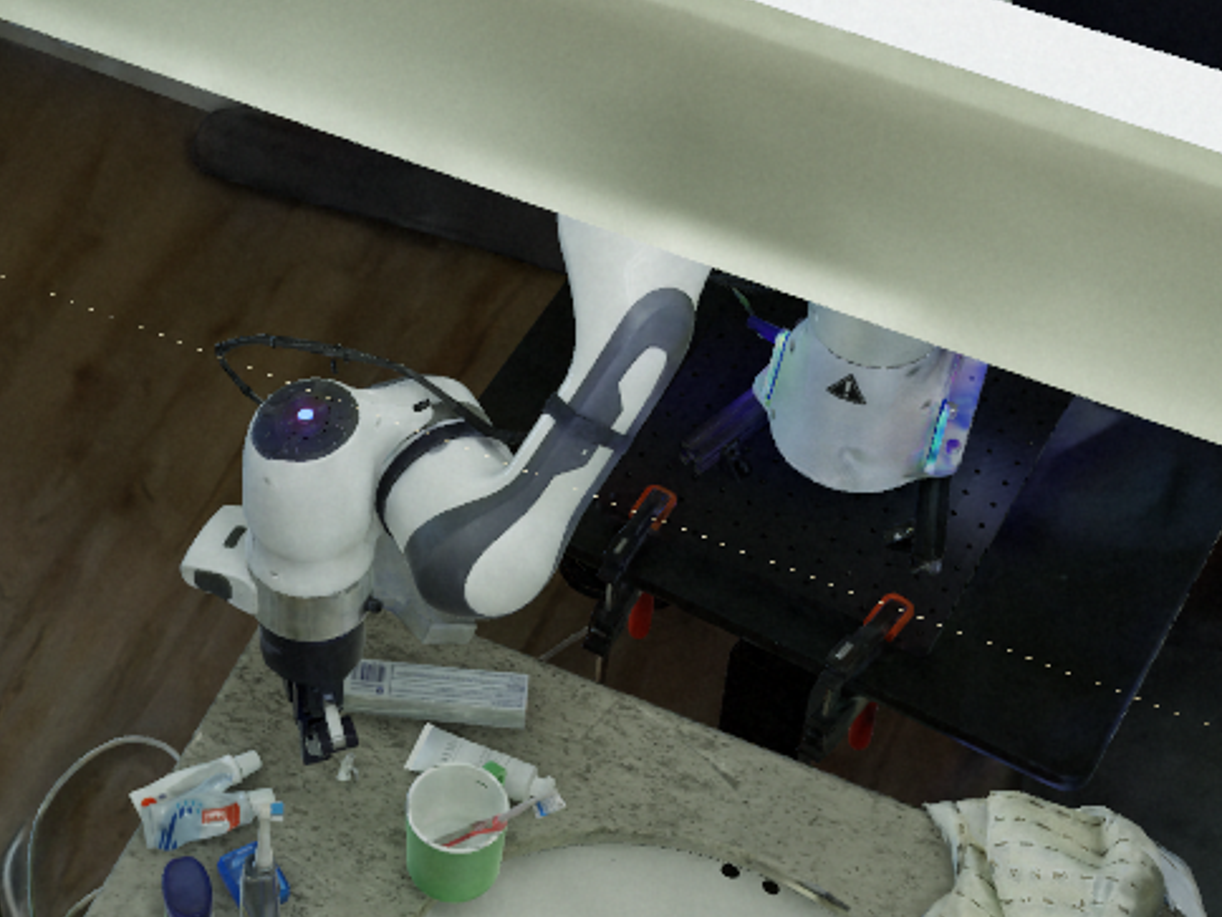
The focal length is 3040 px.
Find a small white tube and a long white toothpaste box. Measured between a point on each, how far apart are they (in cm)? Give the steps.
Small white tube: at (215, 771), depth ≈ 232.0 cm
Long white toothpaste box: at (501, 690), depth ≈ 235.7 cm
Gap across the image ≈ 22.7 cm
Depth gap = 235.7 - 232.0 = 3.7 cm
Straight-line distance = √(gap across the image² + depth gap²) = √(22.7² + 3.7²) = 23.0 cm
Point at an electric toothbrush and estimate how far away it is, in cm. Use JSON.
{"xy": [253, 908], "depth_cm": 211.8}
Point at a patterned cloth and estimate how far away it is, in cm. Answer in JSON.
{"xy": [1049, 893], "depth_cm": 223.4}
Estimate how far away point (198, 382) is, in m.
3.675
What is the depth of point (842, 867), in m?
2.301
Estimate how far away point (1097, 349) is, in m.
1.052
